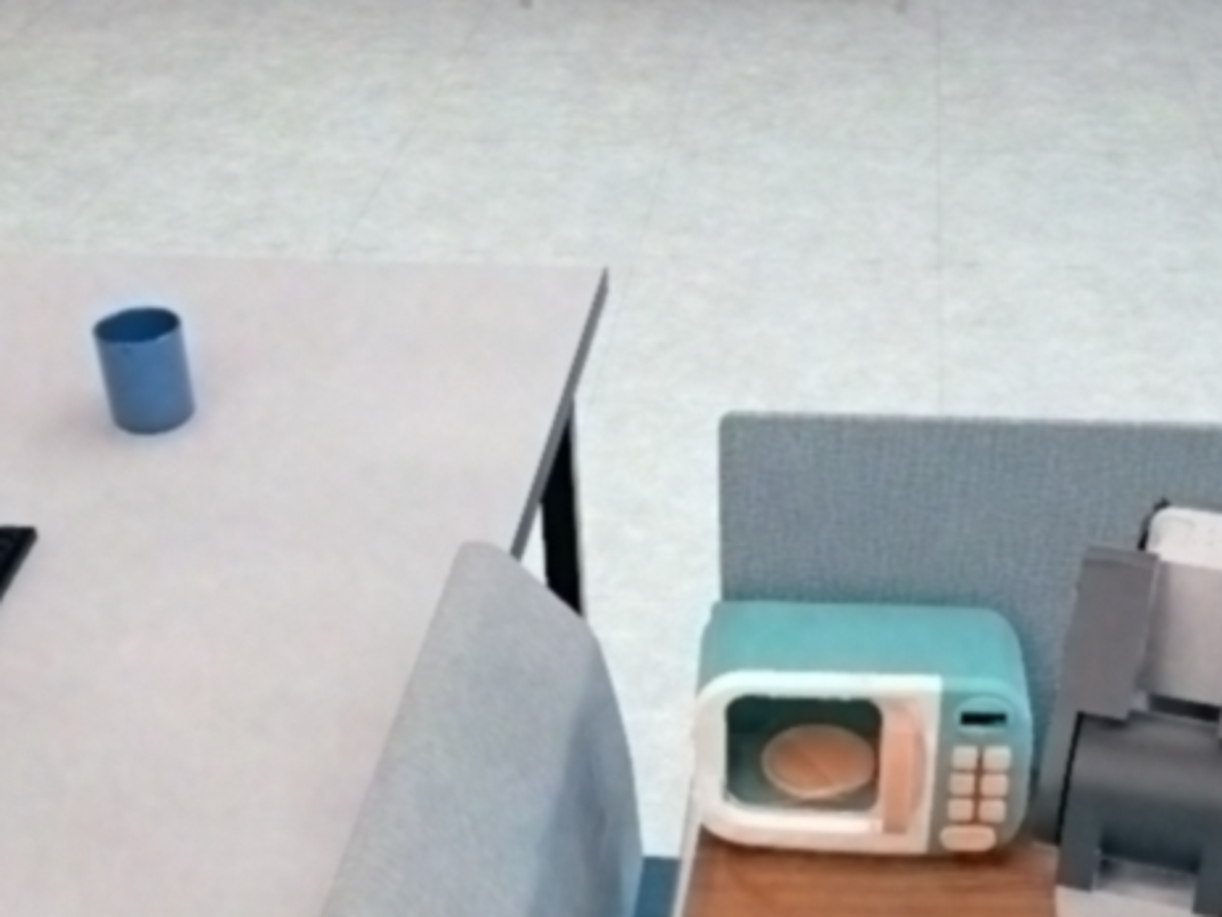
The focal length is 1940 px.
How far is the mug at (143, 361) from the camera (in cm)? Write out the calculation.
True size ~ 12.3 cm
Opposite edges: (133, 308), (158, 434)
Size in the image = sqrt((158 - 133)**2 + (434 - 308)**2) = 128 px
Depth = focal length * true size / size in the image = 1940 * 12.3 / 128 = 186.4 cm
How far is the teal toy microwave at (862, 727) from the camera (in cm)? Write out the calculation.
True size ~ 22.2 cm
Opposite edges: (695, 723), (1032, 732)
Size in the image = sqrt((1032 - 695)**2 + (732 - 723)**2) = 337 px
Depth = focal length * true size / size in the image = 1940 * 22.2 / 337 = 127.8 cm
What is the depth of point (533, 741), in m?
1.337
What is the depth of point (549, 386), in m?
1.865
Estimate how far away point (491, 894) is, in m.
1.211
